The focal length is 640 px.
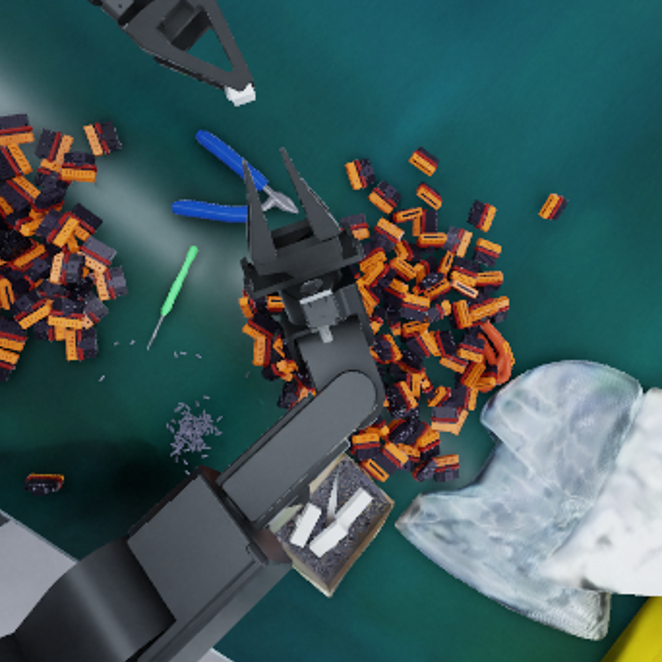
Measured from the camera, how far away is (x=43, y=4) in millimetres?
715

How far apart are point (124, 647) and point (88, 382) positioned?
0.332 m

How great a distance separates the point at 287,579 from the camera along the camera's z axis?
83.2 centimetres

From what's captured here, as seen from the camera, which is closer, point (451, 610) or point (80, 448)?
point (80, 448)

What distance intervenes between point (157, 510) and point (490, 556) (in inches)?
19.01

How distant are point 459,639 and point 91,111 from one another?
0.817m

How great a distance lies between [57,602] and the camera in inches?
21.11

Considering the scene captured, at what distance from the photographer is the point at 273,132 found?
0.777 m

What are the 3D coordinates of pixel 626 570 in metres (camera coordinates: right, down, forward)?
(0.398, 0.314, 0.846)

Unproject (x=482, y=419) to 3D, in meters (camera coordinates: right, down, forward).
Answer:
(0.210, 0.115, 0.855)

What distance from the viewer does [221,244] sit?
0.778m

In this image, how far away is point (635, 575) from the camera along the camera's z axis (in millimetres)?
845

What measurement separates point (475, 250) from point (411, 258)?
4.04 inches

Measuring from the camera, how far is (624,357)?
90.4 centimetres

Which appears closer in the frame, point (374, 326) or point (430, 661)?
point (374, 326)

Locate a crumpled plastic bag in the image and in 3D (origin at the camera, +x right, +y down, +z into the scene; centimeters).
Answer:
(593,413), at (36.4, 11.0, 85.6)

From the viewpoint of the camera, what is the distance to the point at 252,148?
0.774 m
